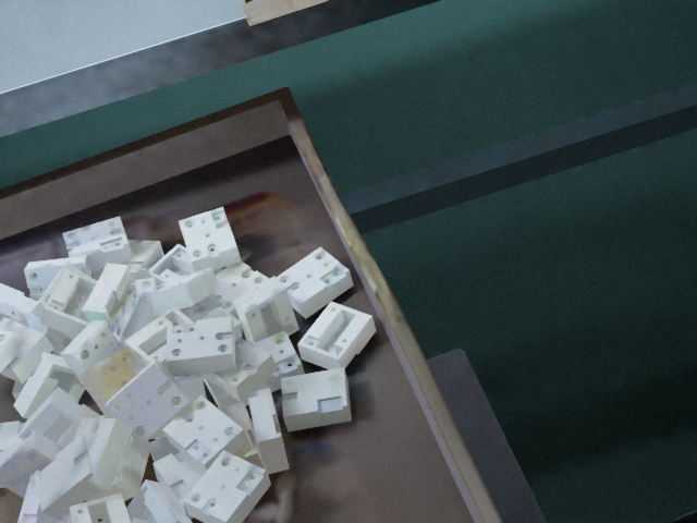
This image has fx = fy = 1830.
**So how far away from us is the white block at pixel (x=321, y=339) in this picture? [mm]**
996

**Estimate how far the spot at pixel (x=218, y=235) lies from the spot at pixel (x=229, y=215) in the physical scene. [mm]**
52

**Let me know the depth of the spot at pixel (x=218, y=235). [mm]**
1041

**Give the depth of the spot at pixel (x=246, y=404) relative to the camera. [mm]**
969

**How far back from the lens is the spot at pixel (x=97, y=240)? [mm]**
1053

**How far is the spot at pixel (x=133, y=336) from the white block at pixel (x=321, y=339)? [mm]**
102

